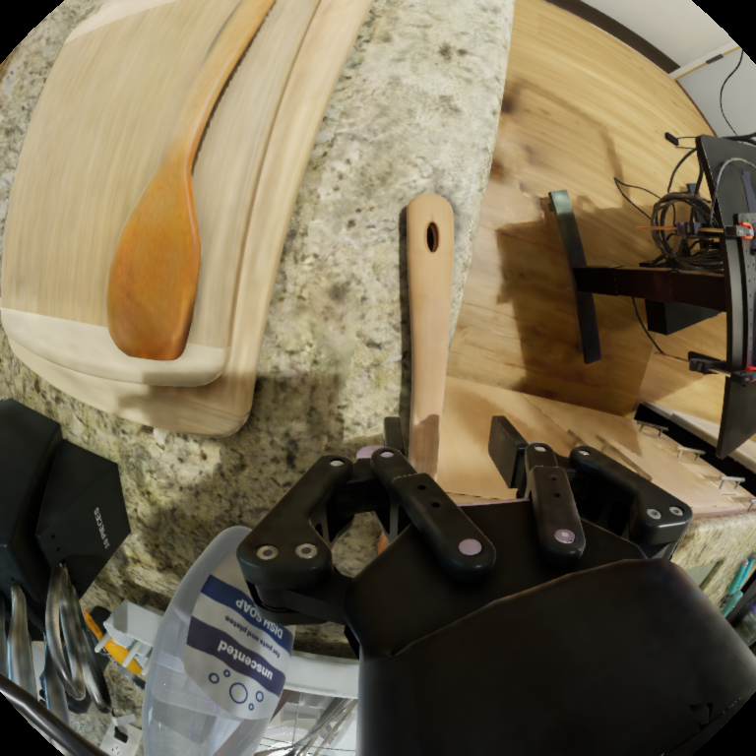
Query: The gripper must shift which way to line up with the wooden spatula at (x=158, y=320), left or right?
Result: left
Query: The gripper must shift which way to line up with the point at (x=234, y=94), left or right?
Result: left
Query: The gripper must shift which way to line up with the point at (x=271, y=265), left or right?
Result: left
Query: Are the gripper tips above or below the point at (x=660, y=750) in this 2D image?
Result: above
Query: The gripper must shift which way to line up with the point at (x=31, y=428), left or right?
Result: left
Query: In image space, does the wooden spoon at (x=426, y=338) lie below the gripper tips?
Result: no
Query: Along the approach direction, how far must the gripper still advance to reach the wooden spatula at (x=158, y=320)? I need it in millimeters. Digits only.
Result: 25
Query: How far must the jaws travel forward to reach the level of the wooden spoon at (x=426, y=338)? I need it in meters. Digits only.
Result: 0.051
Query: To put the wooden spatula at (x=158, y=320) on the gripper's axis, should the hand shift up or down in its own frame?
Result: up
